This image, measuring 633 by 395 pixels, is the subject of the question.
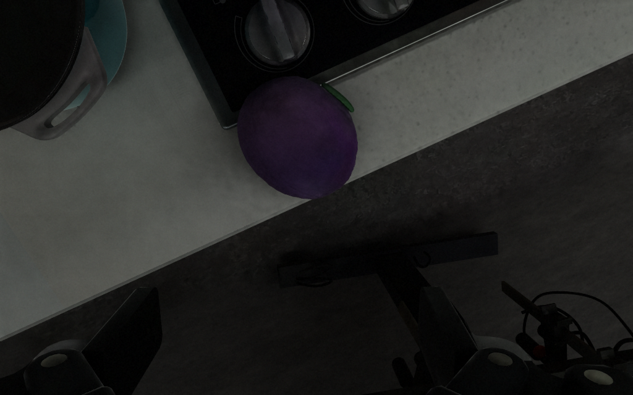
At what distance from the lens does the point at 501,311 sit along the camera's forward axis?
4.433 ft

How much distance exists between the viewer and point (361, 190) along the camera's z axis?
1.22 meters

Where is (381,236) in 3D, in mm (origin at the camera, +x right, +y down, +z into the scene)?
(191, 116, 1259)

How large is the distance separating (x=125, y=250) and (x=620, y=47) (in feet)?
1.26

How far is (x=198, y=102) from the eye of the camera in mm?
289

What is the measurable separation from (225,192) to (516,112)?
113.2 cm

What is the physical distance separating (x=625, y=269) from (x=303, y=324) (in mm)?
1034

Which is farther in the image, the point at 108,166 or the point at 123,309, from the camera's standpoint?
the point at 108,166

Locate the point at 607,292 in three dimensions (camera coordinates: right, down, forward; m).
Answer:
(0.933, 0.305, 1.370)

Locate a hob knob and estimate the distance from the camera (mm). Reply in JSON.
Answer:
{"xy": [276, 38], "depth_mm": 260}

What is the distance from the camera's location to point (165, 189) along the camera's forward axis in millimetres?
300

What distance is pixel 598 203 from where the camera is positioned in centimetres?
129.8

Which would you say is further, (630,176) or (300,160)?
(630,176)

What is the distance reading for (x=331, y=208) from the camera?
4.026ft

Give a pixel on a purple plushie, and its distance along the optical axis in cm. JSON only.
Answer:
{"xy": [298, 153], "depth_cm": 24.1}

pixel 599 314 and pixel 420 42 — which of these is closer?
pixel 420 42

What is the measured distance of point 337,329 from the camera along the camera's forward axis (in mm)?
1314

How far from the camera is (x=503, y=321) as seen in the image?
1.36 meters

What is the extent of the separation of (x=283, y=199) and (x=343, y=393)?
1.23m
